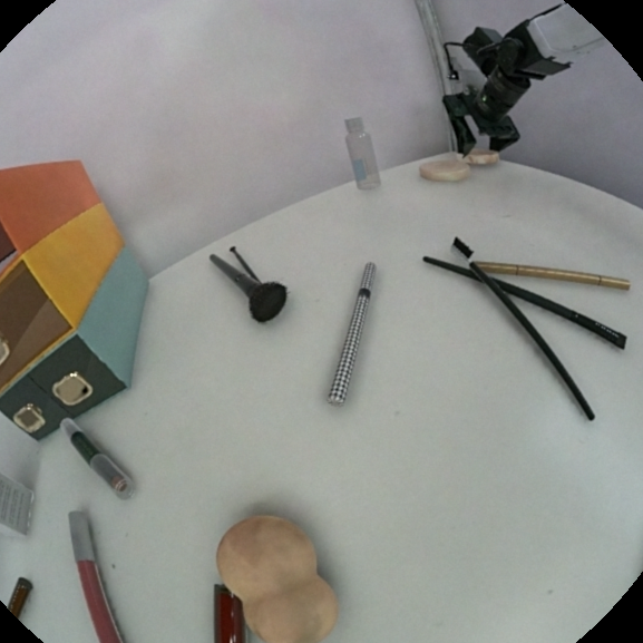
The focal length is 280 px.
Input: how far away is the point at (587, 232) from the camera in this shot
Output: 0.203 meters
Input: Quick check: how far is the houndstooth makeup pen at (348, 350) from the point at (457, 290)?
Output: 0.098 meters
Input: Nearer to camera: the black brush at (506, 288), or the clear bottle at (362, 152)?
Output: the black brush
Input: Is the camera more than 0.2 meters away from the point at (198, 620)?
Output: no
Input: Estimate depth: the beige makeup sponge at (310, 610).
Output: 0.058 meters
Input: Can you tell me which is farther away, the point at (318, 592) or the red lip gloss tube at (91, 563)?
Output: the red lip gloss tube at (91, 563)
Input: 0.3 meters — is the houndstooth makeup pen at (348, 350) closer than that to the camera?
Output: yes
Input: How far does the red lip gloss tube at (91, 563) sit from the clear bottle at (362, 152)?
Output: 0.528 meters
